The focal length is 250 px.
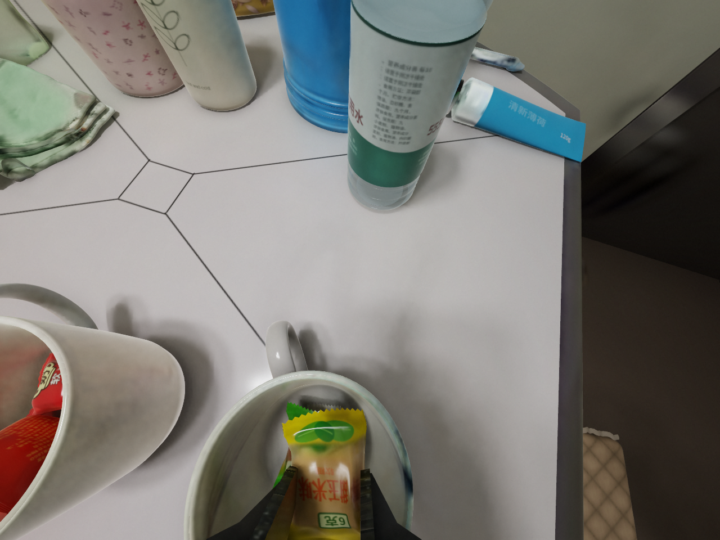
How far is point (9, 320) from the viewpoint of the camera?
0.300 ft

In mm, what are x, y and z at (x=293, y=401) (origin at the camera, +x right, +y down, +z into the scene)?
(-41, 82, 155)

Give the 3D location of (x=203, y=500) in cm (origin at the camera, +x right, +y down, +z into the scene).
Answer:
(-5.9, 8.7, 9.4)

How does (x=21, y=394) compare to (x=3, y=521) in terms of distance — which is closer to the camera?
(x=3, y=521)

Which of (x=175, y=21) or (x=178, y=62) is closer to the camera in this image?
(x=175, y=21)

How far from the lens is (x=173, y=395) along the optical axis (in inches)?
5.42

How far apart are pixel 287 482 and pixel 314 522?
0.018 meters

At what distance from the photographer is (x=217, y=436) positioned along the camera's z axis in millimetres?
96

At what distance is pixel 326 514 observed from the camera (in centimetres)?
8.0

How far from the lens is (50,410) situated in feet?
0.371

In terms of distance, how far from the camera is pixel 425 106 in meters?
0.123

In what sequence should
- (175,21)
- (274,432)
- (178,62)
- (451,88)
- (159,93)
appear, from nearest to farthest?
(451,88) → (274,432) → (175,21) → (178,62) → (159,93)

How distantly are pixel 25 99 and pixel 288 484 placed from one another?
0.362m

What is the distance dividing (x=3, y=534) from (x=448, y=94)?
0.753 ft

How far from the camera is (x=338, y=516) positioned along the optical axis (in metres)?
0.080

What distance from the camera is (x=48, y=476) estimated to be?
79mm

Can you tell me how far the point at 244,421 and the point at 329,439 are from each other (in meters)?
0.049
